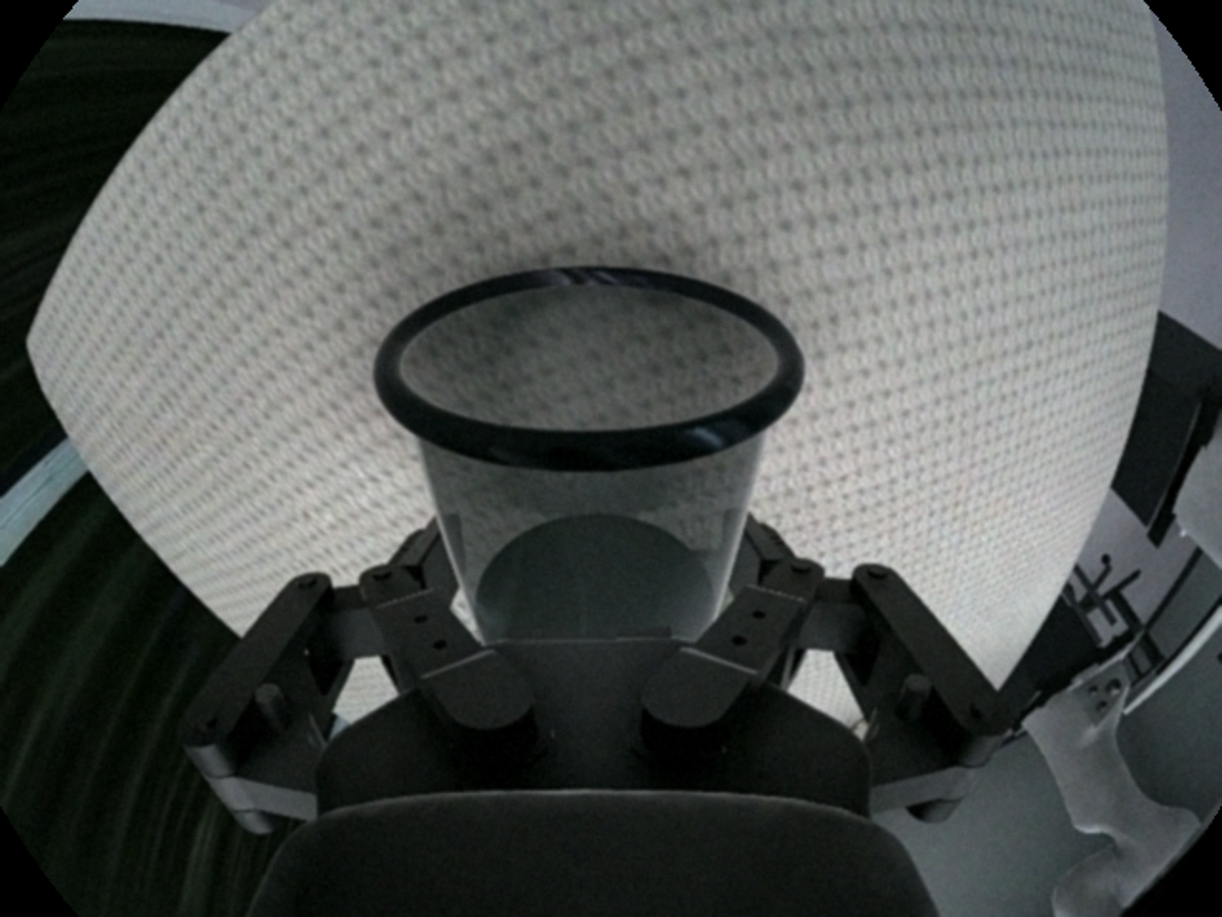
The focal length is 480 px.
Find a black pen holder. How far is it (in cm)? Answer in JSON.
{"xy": [646, 490], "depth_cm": 7.5}
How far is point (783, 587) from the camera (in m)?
0.098
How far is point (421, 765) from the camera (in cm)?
5.4
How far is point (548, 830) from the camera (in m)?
0.024
